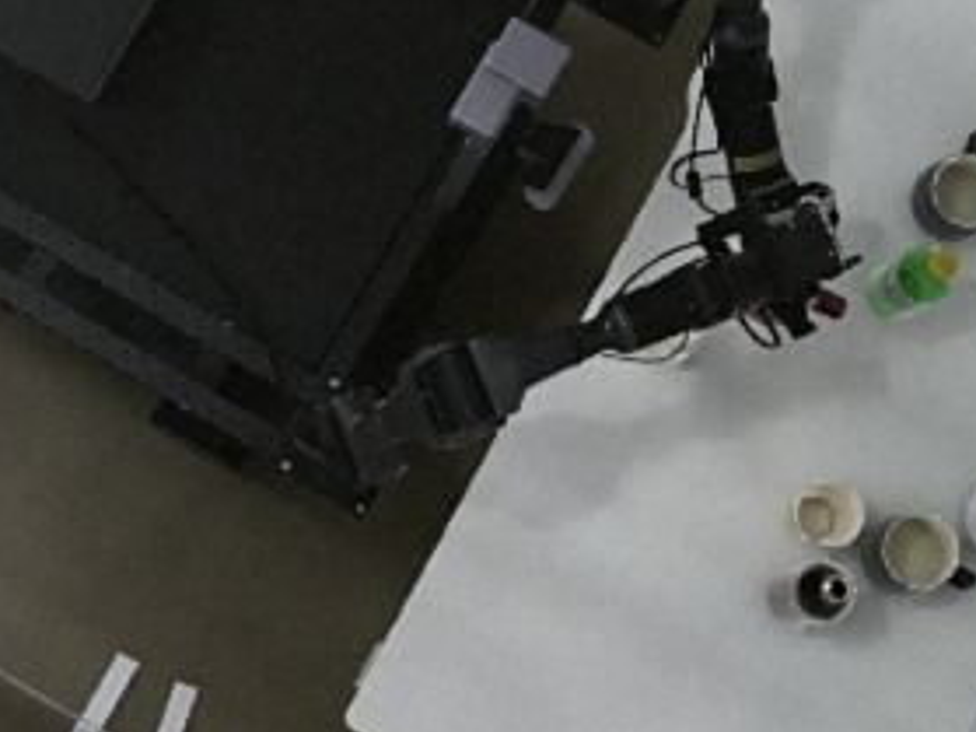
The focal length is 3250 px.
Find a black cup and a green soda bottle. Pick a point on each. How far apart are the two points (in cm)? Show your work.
Black cup: at (886, 548), depth ≈ 354.5 cm
Green soda bottle: at (890, 288), depth ≈ 344.1 cm
Offset across the image ≈ 27.6 cm
Depth offset = 354.5 − 344.1 = 10.4 cm
Straight-line distance = √(offset across the image² + depth offset²) = √(27.6² + 10.4²) = 29.5 cm
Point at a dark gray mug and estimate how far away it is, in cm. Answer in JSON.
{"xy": [942, 208], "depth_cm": 357.1}
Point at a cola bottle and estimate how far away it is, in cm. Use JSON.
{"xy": [820, 590], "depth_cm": 333.6}
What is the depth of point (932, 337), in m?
3.566
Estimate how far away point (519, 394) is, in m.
3.091
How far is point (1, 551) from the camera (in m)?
4.318
